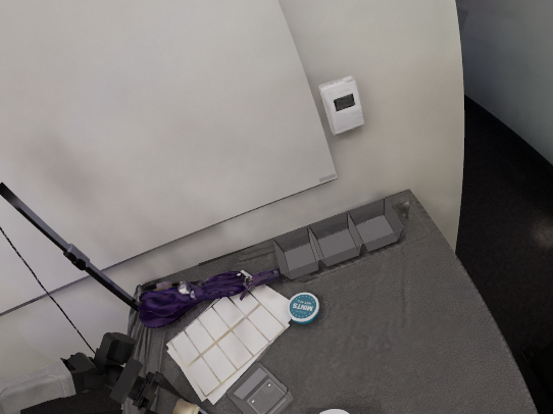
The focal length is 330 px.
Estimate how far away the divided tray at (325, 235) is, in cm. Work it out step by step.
Real span ≈ 33.3 cm
Edges: (277, 261), (396, 217)
Span in pixels = √((396 - 277)² + (261 - 217)²) = 127 px
Depth = focal length · real span / span in pixels = 330 · 33.3 / 127 = 86.5 cm
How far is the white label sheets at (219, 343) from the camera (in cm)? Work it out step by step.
Real span ≈ 31.4 cm
Edges: (186, 377), (273, 290)
Span in pixels = √((273 - 186)² + (377 - 290)²) = 123 px
Depth = focal length · real span / span in pixels = 330 · 31.4 / 123 = 84.2 cm
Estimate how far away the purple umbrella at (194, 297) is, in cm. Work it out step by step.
Real span ≈ 39.7 cm
Edges: (138, 310), (281, 277)
Span in pixels = √((281 - 138)² + (310 - 277)²) = 147 px
Depth = focal length · real span / span in pixels = 330 · 39.7 / 147 = 89.1 cm
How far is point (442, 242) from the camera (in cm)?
74.8
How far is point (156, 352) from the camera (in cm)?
86.1
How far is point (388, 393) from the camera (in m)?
0.585
